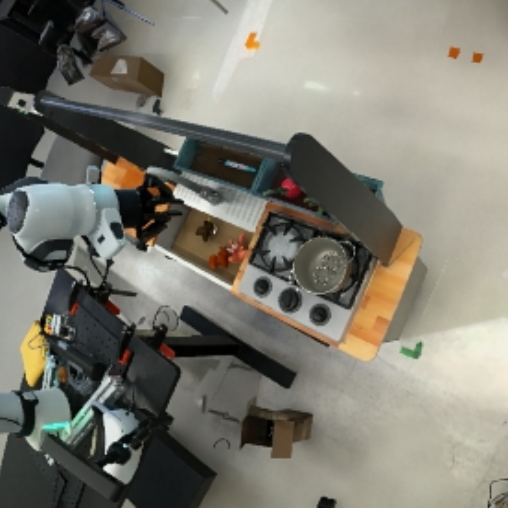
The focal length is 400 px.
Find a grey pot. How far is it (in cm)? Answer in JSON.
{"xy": [304, 258], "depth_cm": 83.3}
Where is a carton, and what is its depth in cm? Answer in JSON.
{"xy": [256, 424], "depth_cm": 126.2}
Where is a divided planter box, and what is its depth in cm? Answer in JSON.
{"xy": [262, 181], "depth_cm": 82.4}
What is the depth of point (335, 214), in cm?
49.5
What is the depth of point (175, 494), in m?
1.34
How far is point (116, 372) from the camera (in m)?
0.90
